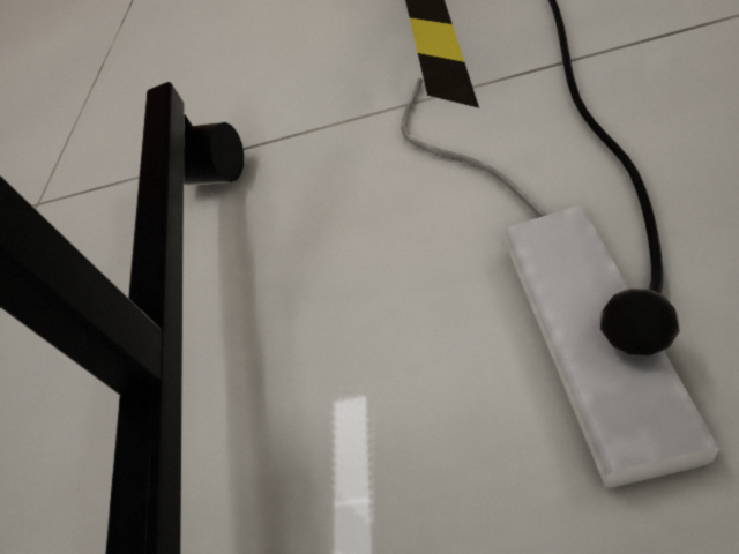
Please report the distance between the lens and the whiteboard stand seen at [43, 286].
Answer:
Depth: 9.5 inches.
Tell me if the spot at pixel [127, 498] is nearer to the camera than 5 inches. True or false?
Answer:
False
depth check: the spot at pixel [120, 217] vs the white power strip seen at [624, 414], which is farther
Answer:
The spot at pixel [120, 217] is more distant.
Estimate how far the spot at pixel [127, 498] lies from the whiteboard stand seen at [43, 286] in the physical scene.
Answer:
~4.2 inches
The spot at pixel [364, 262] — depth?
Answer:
It's about 17.6 inches away.
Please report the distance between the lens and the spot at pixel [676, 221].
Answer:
I'd say 15.3 inches.
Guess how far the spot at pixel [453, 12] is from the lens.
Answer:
I'd estimate 24.8 inches.
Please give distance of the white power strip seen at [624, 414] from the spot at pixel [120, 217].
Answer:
That's roughly 19.3 inches.
